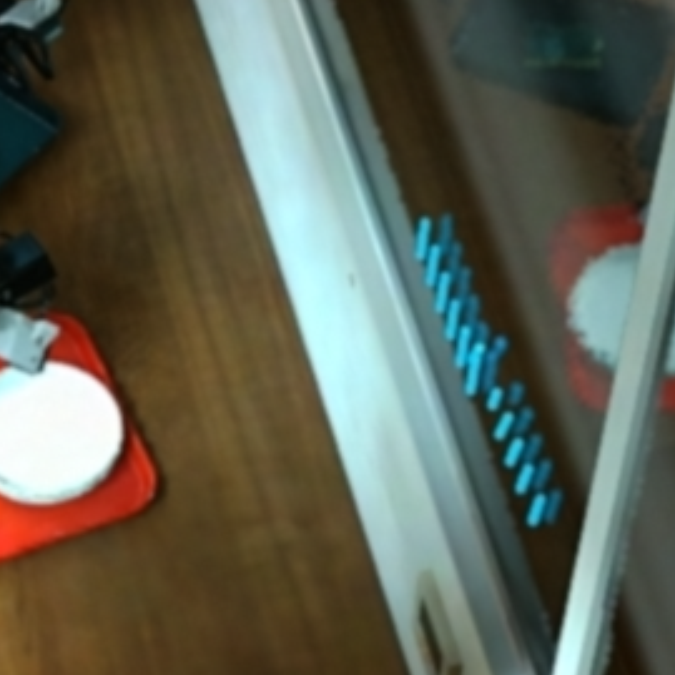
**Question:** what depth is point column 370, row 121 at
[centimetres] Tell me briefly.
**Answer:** About 416 cm from the camera.

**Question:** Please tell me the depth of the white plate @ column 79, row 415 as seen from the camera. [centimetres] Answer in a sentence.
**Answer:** The white plate @ column 79, row 415 sits about 448 cm away.

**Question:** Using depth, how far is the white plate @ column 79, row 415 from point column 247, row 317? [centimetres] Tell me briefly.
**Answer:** roughly 25 cm

